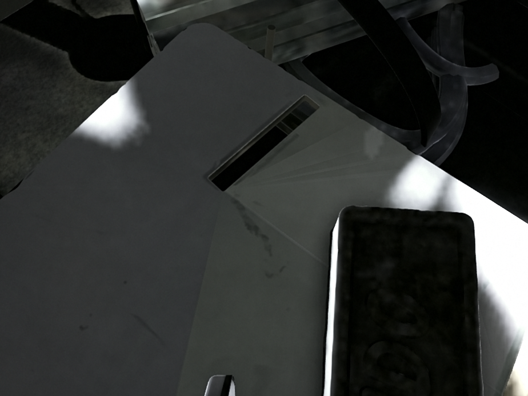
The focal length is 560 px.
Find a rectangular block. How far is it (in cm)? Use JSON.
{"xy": [410, 329], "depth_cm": 18.8}
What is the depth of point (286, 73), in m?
0.265
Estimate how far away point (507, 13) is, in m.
0.352
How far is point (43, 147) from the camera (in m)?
0.338
